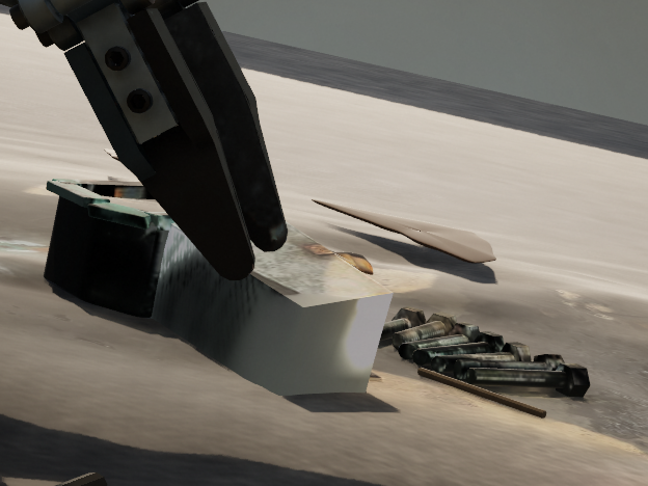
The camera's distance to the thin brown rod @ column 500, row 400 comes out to 1.4 m.
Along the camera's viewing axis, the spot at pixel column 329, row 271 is 1.3 m out.
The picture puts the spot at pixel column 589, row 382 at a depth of 1.4 m.
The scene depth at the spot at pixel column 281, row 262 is 1.3 m.
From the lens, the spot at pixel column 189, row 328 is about 1.4 m away.
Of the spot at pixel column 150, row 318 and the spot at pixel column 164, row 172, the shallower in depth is the spot at pixel column 164, row 172.
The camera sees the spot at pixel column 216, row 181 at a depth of 0.5 m.
